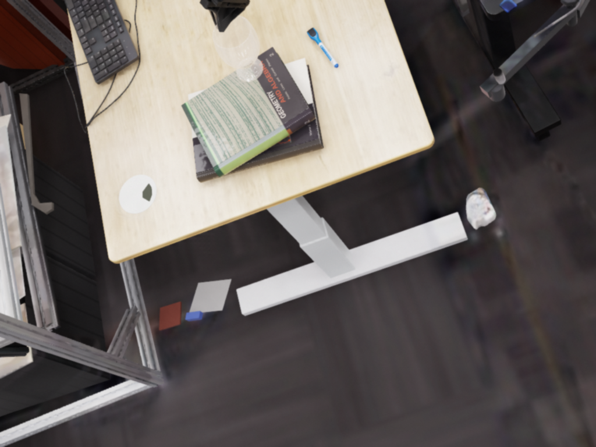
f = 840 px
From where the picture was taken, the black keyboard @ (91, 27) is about 207 cm away.
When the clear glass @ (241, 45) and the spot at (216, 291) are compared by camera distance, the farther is the spot at (216, 291).
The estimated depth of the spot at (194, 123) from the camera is 183 cm.
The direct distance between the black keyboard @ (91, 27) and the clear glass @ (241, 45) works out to 61 cm.
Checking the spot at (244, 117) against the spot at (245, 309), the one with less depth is the spot at (244, 117).
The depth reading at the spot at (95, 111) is 201 cm.
